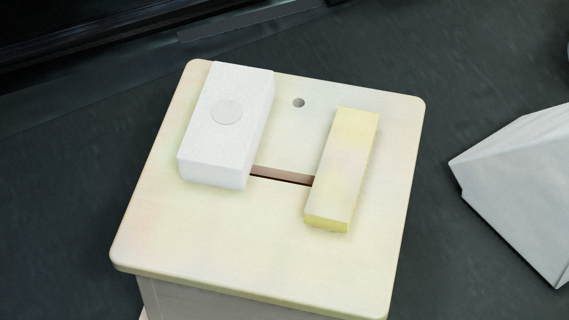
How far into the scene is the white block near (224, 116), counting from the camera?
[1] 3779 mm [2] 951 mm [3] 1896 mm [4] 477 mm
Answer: 4
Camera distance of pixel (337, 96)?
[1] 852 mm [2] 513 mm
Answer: 2
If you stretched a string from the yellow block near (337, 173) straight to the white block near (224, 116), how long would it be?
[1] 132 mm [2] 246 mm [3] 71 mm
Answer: 3
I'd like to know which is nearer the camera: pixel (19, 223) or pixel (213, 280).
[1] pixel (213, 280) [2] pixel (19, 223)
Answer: 1
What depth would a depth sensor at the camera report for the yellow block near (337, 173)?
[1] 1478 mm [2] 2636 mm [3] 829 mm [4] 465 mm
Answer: 4
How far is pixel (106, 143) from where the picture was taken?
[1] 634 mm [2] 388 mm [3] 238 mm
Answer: 1
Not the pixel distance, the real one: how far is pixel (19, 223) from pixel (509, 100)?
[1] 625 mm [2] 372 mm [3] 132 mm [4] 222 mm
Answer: 2
